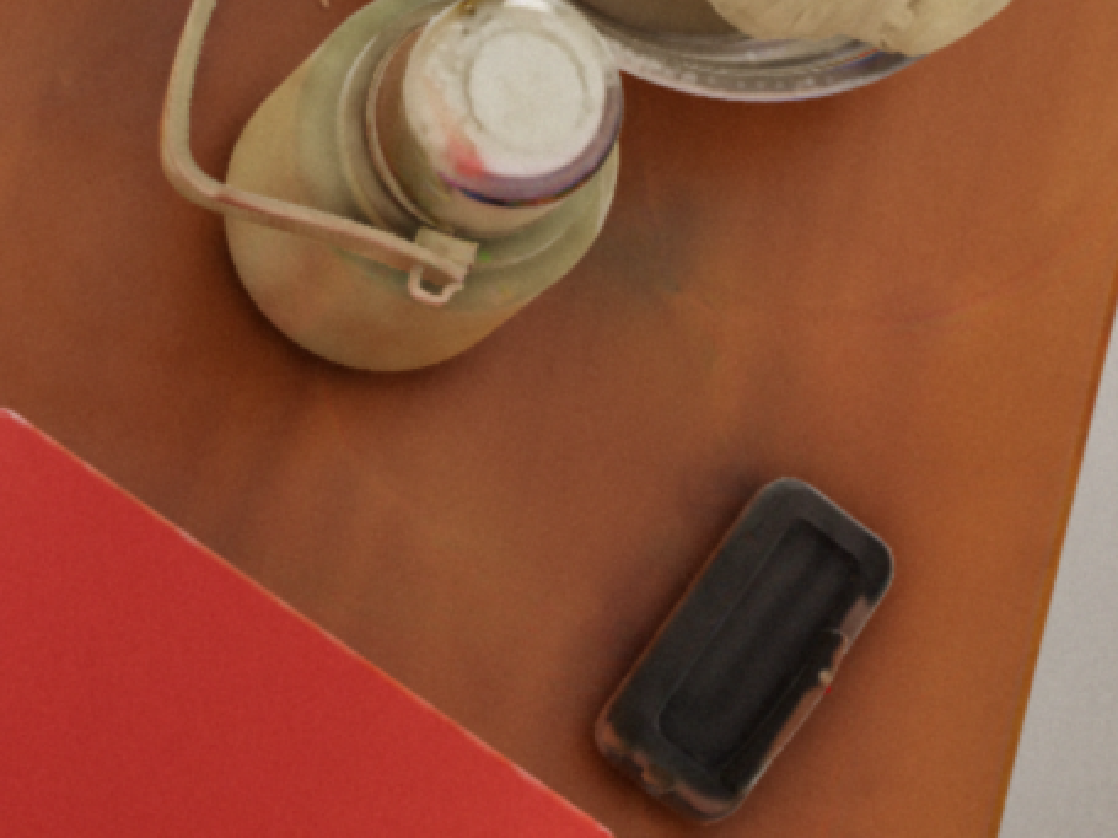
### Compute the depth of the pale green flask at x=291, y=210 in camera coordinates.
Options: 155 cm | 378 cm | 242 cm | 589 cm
242 cm

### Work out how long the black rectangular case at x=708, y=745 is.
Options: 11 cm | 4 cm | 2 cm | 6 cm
11 cm

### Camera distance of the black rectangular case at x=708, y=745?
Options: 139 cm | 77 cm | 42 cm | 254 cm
254 cm

